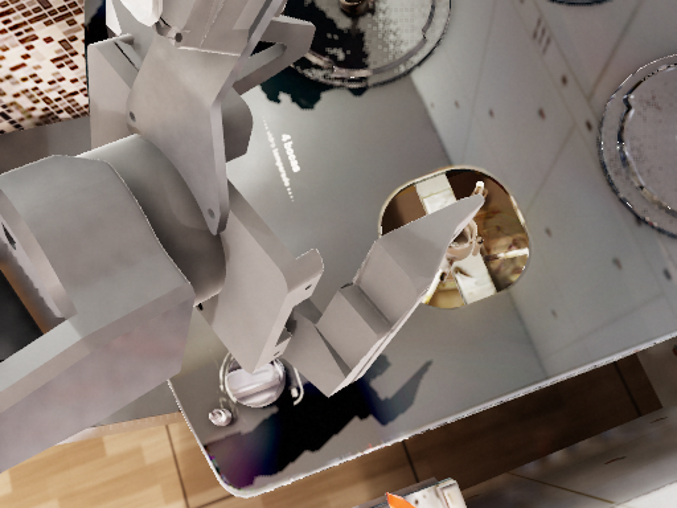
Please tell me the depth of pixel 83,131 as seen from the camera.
Roughly 50.9 inches from the viewpoint.

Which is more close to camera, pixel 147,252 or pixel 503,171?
pixel 147,252

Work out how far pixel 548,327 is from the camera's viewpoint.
Estimated at 19.4 inches.

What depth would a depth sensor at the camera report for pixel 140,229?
Estimated at 6.6 inches.

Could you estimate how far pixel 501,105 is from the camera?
Roughly 21.5 inches.

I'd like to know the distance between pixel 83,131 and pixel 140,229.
I get 48.6 inches.

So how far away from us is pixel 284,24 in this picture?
Looks like 10.1 inches.

